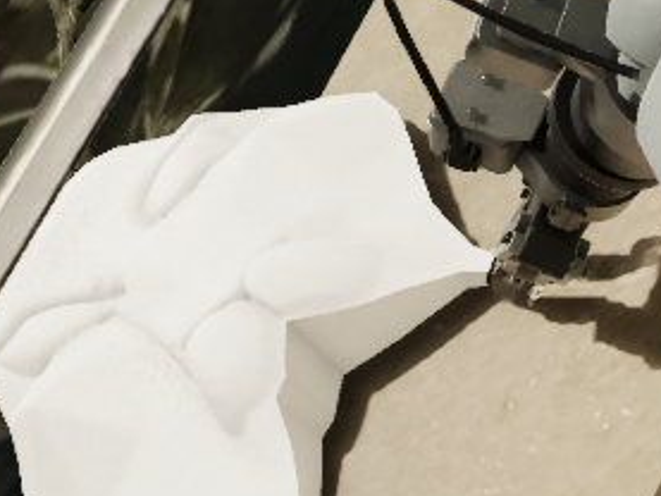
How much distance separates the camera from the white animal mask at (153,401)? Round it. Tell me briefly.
About 6 feet.
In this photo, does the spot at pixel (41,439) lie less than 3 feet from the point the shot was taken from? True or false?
False
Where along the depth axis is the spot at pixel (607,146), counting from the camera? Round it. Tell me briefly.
Estimated at 5 feet.
